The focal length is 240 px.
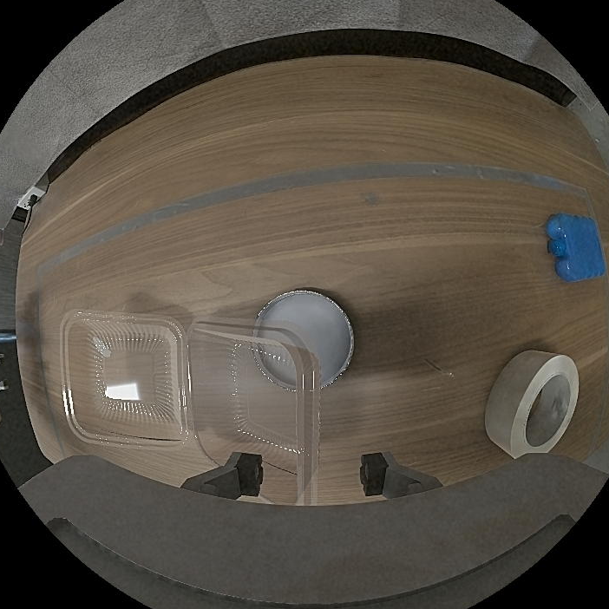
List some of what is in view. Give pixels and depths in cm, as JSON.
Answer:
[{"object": "clear clamshell container", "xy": [160, 396], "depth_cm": 21.5}]

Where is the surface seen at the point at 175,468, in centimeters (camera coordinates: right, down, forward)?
(-16.0, 20.5, 22.1)

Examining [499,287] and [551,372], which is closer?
[551,372]

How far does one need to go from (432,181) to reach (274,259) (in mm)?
182

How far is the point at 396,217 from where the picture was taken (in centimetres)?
20.5

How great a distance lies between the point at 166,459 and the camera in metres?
0.223

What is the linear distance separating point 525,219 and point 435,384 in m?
0.223

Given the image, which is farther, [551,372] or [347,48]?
[347,48]

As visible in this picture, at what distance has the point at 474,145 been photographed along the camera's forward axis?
0.197 metres

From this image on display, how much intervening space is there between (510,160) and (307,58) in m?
0.326

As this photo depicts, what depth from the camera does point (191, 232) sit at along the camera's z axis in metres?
0.228

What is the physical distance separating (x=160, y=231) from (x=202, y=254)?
0.070m

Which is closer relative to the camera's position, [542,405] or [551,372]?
[551,372]

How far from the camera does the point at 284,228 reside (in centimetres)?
21.7

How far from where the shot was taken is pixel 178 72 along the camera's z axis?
221mm

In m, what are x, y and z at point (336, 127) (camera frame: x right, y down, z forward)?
(0.034, -0.197, 0.216)

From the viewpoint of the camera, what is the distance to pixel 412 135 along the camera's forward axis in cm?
20.6

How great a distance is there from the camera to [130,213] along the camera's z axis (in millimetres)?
242
